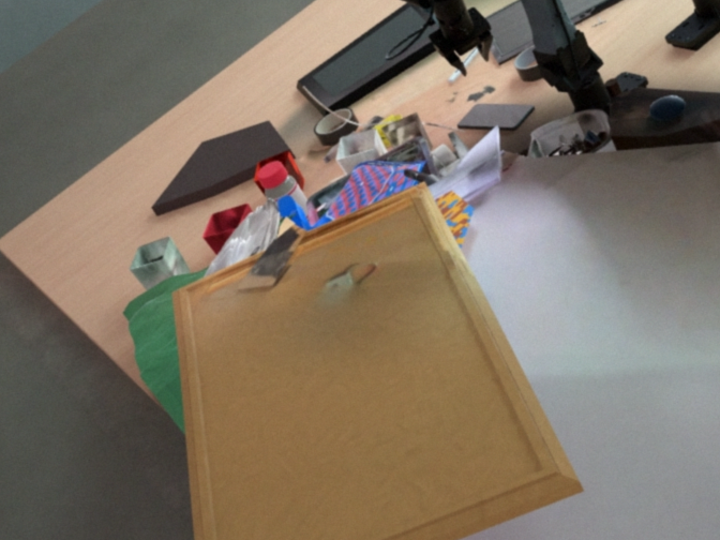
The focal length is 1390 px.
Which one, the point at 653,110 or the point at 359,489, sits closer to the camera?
the point at 359,489

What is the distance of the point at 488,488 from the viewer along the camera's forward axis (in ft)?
4.684

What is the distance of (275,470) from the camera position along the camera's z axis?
1.617 meters

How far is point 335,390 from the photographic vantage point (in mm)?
1695

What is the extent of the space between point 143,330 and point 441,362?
916mm

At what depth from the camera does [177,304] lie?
2066mm

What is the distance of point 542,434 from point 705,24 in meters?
1.232

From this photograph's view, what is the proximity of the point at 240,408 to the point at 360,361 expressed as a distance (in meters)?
0.168

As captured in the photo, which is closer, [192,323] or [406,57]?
[192,323]

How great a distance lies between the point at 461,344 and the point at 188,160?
151.1 centimetres

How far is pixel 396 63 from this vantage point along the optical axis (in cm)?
293.2

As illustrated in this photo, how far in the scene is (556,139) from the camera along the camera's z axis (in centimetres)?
229.8

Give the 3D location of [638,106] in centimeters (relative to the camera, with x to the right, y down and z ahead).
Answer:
(43.6, -25.6, 218.2)

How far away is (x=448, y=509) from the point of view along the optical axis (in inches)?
55.86

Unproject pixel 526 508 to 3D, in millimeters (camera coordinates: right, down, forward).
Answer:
(167, 239, 1394)

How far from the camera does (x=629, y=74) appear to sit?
243.4 centimetres

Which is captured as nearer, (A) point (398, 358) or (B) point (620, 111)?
(A) point (398, 358)
